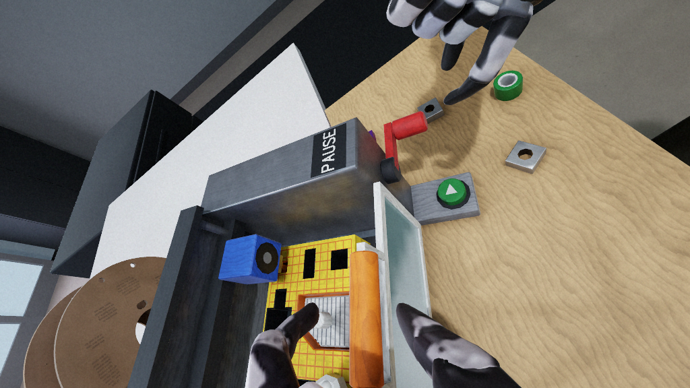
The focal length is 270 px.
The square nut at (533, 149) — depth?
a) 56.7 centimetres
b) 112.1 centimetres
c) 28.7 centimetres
c)
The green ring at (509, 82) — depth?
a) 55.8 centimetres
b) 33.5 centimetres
b)
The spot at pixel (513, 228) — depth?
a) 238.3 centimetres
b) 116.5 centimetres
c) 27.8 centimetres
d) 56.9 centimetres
c)
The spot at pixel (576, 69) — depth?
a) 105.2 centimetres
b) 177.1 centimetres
a)
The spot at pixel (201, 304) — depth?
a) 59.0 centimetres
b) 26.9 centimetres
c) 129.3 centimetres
b)
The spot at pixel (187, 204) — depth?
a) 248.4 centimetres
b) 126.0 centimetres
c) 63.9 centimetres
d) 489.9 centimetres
c)
